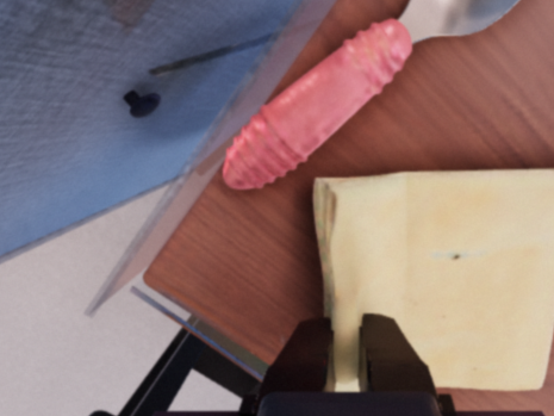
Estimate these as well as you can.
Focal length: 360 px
Depth estimate for the surface at column 249, row 147, please. 13.6 cm.
Depth estimate for the surface at column 73, row 305, please. 110.8 cm.
Depth estimate for the surface at column 120, row 296, please. 107.2 cm.
